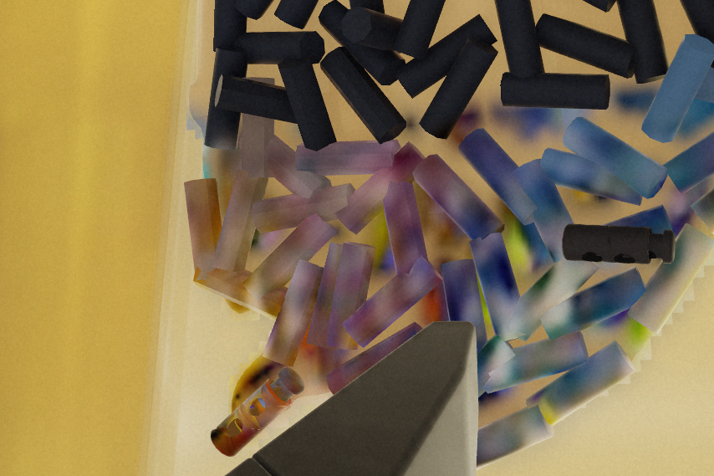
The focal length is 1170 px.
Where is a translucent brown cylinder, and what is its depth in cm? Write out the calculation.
Pixel: (249, 425)
Edge pixels: (216, 449), (298, 374)
Apparent size = sqrt((298 - 216)^2 + (449 - 374)^2) = 111 px
Real size ≈ 2.4 cm
Distance = focal length * real size / apparent size = 1170 * 2.4 / 111 = 25.3 cm
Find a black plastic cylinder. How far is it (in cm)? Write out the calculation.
Pixel: (591, 238)
Edge pixels: (561, 241), (675, 246)
Apparent size = sqrt((675 - 561)^2 + (246 - 241)^2) = 114 px
Real size ≈ 2.4 cm
Distance = focal length * real size / apparent size = 1170 * 2.4 / 114 = 24.6 cm
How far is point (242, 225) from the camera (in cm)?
27.3
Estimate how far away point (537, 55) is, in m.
0.260
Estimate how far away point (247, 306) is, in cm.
27.2
